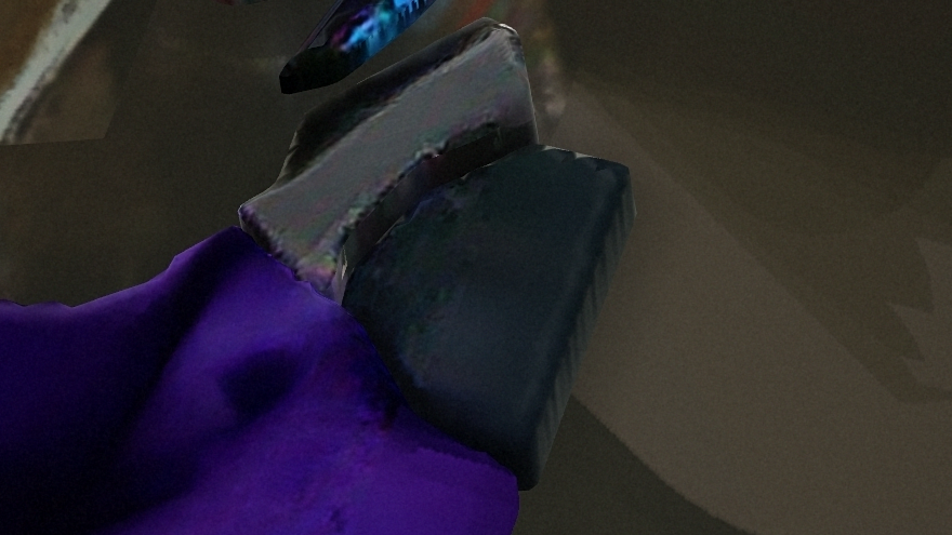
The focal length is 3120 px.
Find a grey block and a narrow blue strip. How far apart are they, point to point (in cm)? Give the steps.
Grey block: at (346, 210), depth: about 57.3 cm
Narrow blue strip: at (366, 19), depth: about 59.0 cm
Offset in the image plane: about 3.7 cm
Depth offset = 59.0 - 57.3 = 1.7 cm
Straight-line distance = sqrt(offset in the image plane^2 + depth offset^2) = sqrt(3.7^2 + 1.7^2) = 4.1 cm
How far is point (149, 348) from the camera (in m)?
0.584
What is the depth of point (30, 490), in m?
0.576
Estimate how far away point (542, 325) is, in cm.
57.9
